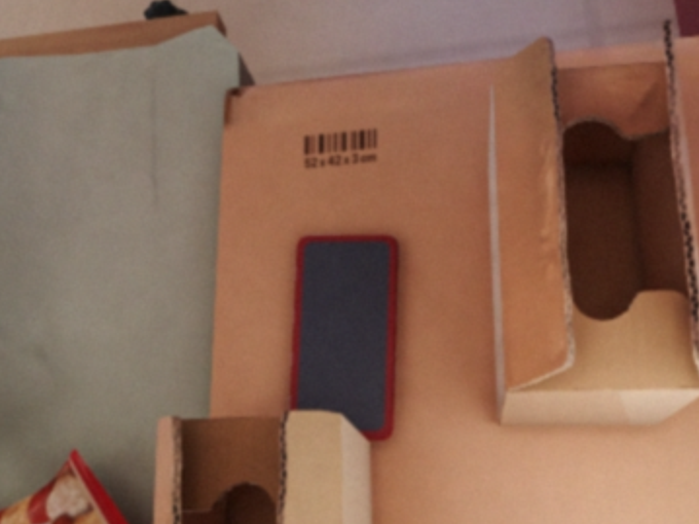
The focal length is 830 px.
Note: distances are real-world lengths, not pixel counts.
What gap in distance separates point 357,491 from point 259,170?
29.5cm

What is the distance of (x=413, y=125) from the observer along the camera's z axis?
68.8 cm

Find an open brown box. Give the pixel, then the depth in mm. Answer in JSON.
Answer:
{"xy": [585, 174], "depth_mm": 645}

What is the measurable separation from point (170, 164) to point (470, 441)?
0.362 metres

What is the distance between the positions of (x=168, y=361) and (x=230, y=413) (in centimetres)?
8.9

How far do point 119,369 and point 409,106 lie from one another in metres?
0.326

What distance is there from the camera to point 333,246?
0.653 metres

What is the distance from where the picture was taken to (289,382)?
63.1 centimetres

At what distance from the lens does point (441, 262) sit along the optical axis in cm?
64.6

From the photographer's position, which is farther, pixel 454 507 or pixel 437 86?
pixel 437 86

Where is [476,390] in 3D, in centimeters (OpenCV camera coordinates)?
(9.4, 9.5, 60.9)

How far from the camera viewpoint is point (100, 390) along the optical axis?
68.6 centimetres

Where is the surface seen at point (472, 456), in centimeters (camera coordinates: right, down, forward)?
(8.9, 14.1, 59.3)

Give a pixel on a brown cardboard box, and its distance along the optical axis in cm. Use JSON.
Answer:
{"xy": [234, 499], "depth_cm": 60.0}

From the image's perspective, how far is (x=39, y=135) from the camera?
777mm

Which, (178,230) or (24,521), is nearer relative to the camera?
(24,521)

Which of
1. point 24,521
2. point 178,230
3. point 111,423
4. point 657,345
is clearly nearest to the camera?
point 657,345

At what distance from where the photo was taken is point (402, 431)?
0.607m

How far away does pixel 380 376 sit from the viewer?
61.4 cm

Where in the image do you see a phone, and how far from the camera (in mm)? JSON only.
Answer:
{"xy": [363, 318], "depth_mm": 631}
